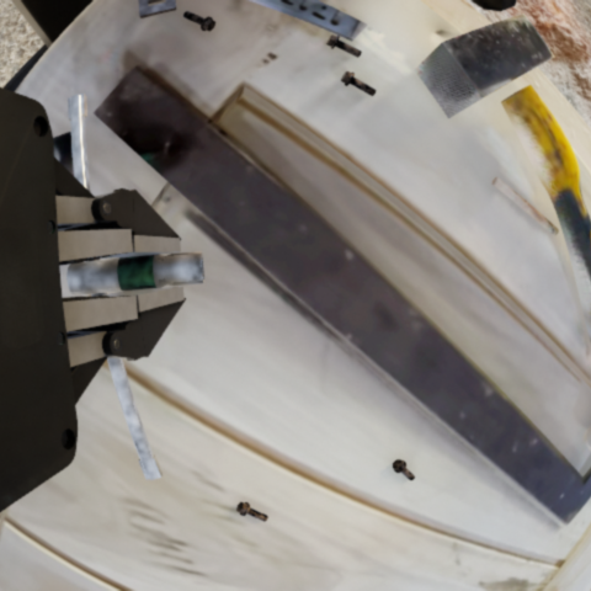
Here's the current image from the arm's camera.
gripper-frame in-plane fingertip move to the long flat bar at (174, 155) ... 2.1 centimetres left and 6.7 centimetres up
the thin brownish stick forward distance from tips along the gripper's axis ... 13.0 centimetres
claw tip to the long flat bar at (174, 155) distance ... 8.9 centimetres
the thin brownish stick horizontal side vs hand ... Right
